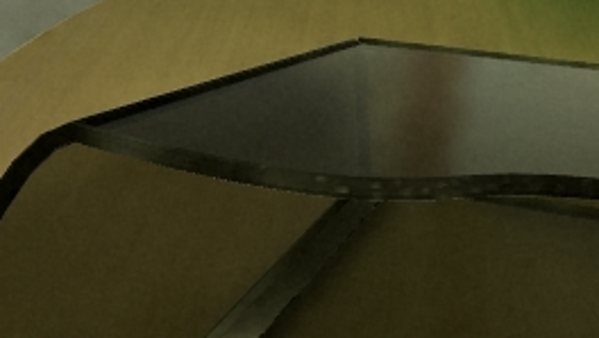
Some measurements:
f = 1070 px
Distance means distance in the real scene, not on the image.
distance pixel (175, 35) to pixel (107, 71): 52 mm
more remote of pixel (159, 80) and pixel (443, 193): Pixel (159, 80)
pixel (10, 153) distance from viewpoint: 410 mm
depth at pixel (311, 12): 545 mm
